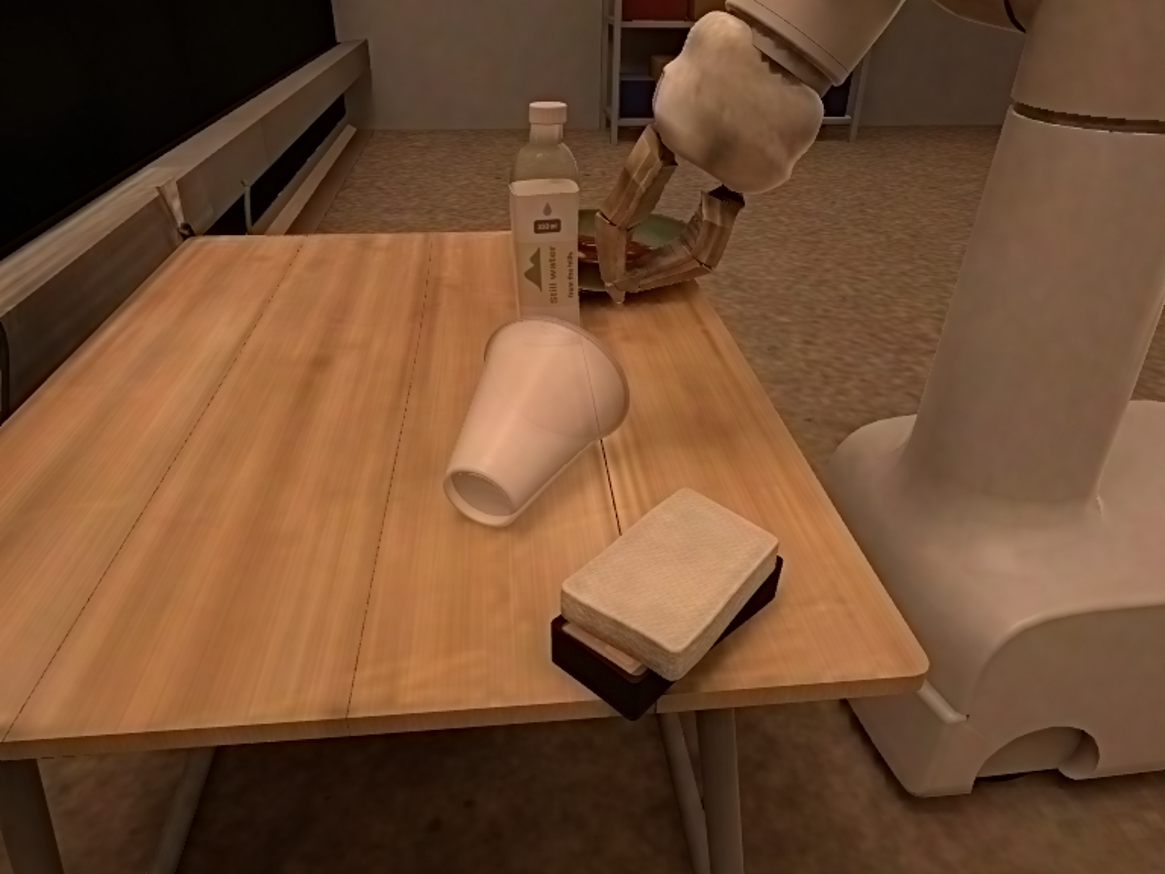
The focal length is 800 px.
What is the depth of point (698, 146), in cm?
44.3
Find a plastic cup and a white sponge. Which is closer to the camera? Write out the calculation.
Plastic cup: pixel (549, 390), depth ≈ 51.8 cm
White sponge: pixel (671, 554), depth ≈ 42.2 cm
Compare the depths: 42.2 < 51.8
Closer: white sponge
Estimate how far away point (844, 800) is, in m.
0.857
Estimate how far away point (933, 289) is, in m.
2.212
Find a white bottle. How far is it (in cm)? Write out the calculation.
Location: (551, 185)
Opposite edges: (511, 224), (577, 224)
Span in pixels = 577 − 511 = 66 px
True span ≈ 5.8 cm
Depth = focal length × true span ÷ span in pixels = 800 × 5.8 ÷ 66 = 70.3 cm
